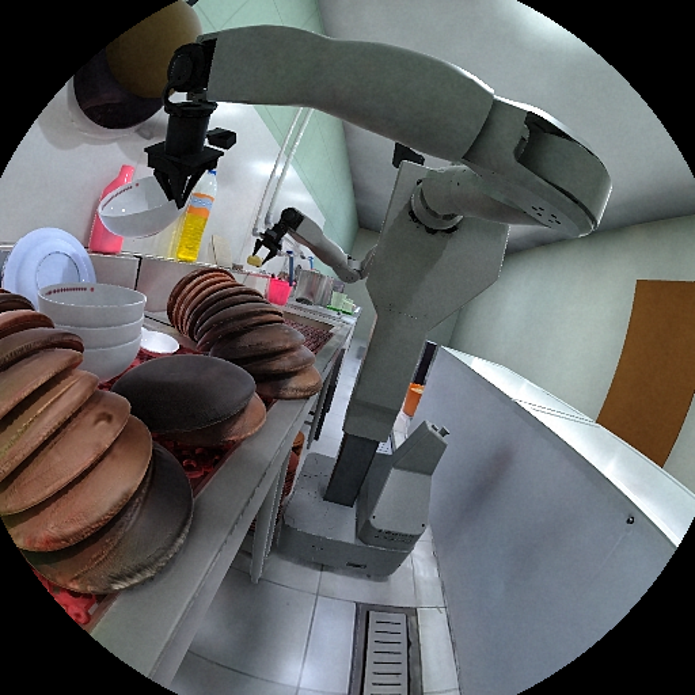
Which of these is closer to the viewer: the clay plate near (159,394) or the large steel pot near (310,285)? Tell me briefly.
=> The clay plate is closer.
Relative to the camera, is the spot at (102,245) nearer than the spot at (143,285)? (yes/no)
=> yes
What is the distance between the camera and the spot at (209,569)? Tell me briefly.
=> It's roughly 0.115 m from the lens.
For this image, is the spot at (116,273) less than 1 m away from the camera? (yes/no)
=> yes
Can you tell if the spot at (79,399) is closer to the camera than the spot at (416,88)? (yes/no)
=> yes
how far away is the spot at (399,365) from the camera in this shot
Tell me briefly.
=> 0.772 m or so.
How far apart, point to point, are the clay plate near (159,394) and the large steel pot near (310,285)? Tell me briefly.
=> Just about 1.847 m.
